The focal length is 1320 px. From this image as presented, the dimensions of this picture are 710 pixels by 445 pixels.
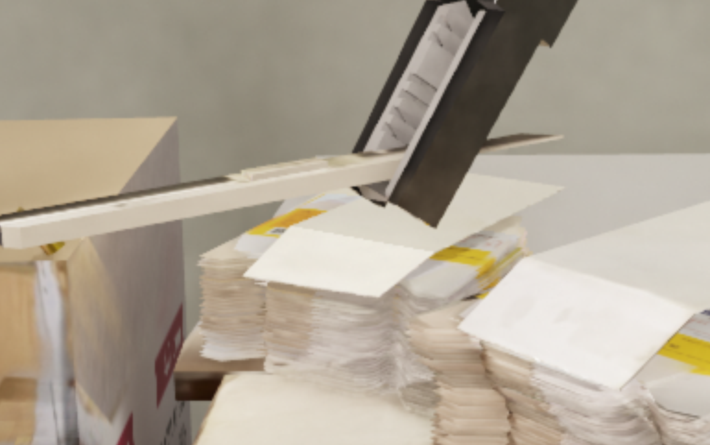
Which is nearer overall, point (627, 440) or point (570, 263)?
point (627, 440)

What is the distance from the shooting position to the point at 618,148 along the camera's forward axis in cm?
222.0

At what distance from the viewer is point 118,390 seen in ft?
3.364

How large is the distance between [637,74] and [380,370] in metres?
1.463

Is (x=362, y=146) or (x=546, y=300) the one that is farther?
(x=546, y=300)

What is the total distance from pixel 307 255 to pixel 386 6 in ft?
4.645

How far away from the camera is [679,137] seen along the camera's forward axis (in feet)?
7.203

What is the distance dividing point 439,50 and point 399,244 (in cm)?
58.4

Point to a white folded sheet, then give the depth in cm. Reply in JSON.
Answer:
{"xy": [596, 327], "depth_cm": 65.6}

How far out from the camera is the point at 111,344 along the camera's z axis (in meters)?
0.998

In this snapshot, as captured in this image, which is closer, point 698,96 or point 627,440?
point 627,440

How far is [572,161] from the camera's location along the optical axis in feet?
4.440

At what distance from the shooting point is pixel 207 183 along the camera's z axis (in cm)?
25.7

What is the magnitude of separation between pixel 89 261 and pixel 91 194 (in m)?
0.106

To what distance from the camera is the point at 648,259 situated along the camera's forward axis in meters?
0.721

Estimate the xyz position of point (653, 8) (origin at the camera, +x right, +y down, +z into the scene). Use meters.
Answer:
(0.484, -0.347, 2.142)

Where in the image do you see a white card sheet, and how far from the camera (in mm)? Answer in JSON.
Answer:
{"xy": [340, 250], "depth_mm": 867}

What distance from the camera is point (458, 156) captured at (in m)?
0.271

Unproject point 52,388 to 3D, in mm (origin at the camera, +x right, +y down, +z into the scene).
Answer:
(-205, 112, 887)
